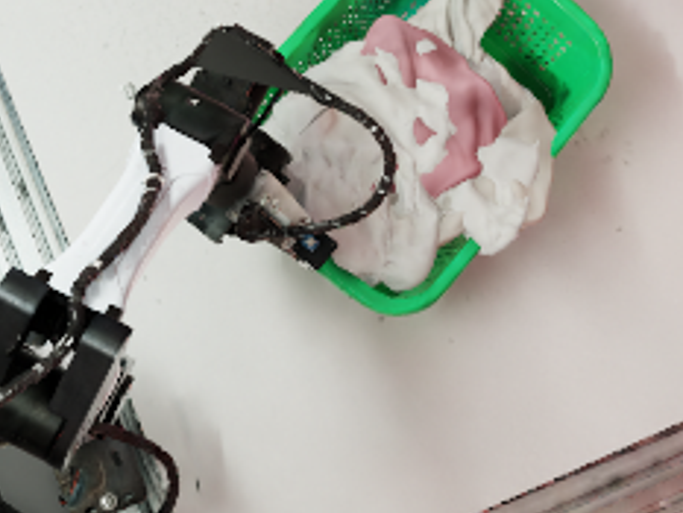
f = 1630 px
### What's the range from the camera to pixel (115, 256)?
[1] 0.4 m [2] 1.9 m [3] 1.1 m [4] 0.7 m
[3]

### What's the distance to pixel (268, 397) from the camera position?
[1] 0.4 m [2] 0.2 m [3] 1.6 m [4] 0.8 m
[3]

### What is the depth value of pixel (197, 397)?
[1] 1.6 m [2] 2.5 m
[1]

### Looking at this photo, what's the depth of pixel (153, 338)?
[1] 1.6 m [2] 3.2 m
[1]

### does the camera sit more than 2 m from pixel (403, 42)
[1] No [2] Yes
[1]

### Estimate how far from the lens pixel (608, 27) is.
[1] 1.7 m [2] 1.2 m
[1]

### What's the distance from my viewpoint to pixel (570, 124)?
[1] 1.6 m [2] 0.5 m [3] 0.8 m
[1]

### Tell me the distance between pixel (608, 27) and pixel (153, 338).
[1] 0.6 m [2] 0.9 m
[1]

